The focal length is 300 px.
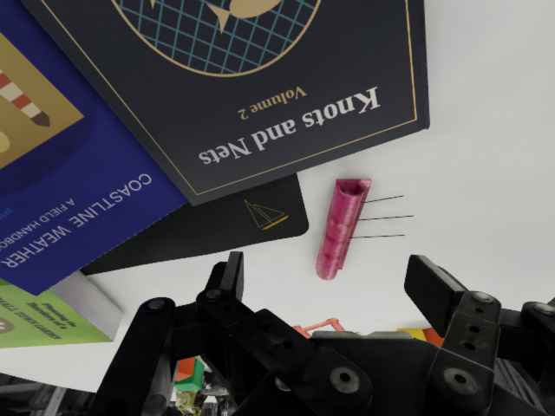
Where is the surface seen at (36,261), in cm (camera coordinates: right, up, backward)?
(-21.2, -4.7, -26.3)

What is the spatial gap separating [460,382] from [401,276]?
1.383ft

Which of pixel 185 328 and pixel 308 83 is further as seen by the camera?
pixel 308 83

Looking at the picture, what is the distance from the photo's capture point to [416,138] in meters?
0.287

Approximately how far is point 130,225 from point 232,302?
8.28 inches

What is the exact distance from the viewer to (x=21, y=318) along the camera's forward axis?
0.415 m

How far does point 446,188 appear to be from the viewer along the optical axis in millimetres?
332

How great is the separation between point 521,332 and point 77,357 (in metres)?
0.797

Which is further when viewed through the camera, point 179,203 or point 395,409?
point 179,203

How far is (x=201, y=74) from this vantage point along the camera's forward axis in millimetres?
192

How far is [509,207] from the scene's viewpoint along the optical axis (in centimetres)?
35.5

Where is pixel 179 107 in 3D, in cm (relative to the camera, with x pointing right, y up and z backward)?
(-6.8, 6.9, -20.7)

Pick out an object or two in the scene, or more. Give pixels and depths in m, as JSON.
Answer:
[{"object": "pink tube", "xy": [339, 224], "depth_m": 0.326}]

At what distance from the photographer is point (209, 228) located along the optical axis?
14.38 inches

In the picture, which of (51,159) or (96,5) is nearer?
(96,5)

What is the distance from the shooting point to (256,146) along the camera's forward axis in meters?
0.230

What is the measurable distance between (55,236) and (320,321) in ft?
1.439

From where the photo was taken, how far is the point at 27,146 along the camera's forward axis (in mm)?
213
